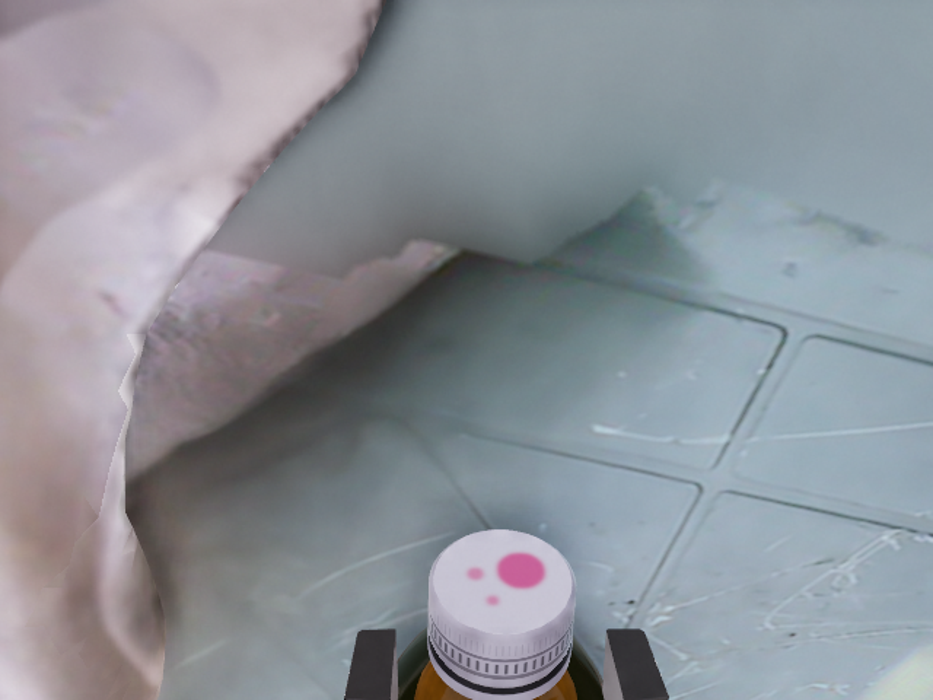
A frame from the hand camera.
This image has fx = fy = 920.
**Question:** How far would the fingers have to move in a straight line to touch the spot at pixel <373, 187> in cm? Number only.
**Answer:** 9.4

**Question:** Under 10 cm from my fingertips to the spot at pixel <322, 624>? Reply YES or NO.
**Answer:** YES

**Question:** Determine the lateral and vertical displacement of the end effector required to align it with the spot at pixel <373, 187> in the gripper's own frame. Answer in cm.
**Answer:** left 2.2, up 9.1

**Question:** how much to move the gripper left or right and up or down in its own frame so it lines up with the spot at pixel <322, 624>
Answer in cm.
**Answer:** left 4.0, down 1.8

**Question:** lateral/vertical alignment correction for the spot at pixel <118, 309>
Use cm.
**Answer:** left 6.9, up 6.8

